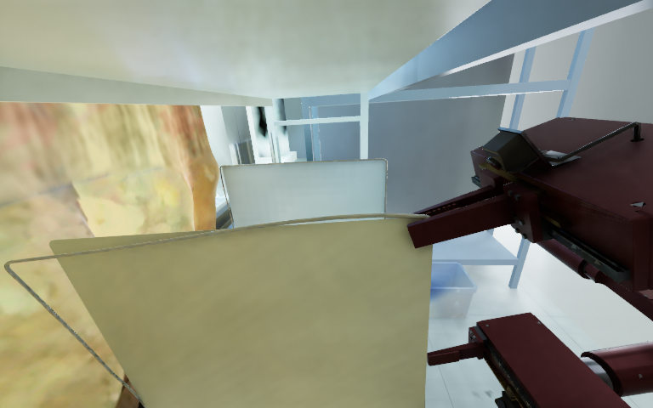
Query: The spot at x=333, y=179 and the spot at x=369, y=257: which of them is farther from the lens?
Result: the spot at x=333, y=179
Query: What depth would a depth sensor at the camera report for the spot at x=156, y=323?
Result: 0.276 m
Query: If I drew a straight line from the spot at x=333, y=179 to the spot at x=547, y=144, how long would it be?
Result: 0.399 m
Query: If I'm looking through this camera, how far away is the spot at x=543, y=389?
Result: 0.273 m
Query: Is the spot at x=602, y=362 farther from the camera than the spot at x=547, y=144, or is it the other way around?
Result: the spot at x=602, y=362
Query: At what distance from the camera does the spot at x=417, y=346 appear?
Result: 0.252 m
